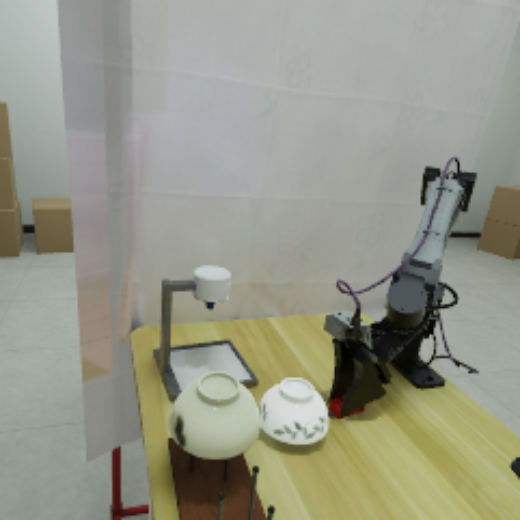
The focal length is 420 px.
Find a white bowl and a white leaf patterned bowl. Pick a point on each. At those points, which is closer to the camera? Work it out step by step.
White bowl: pixel (231, 423), depth ≈ 48.2 cm
White leaf patterned bowl: pixel (296, 402), depth ≈ 61.4 cm
Compare the depths: 48.2 < 61.4
Closer: white bowl
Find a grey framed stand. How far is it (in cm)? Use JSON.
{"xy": [182, 372], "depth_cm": 76.3}
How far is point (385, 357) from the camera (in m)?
0.67
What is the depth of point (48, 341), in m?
2.18
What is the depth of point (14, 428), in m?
1.59
